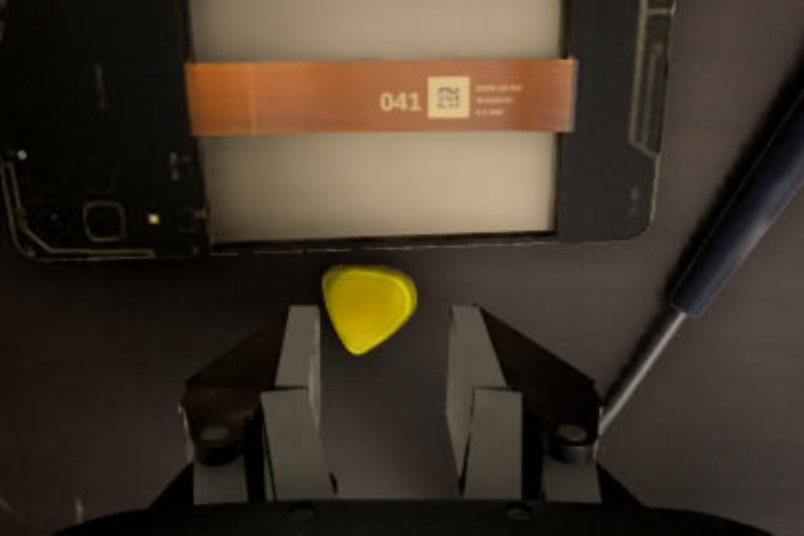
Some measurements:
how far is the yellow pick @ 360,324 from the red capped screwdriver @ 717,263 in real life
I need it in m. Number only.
0.092
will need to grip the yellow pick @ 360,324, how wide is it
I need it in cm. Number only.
2.4
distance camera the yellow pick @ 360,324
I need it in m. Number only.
0.217
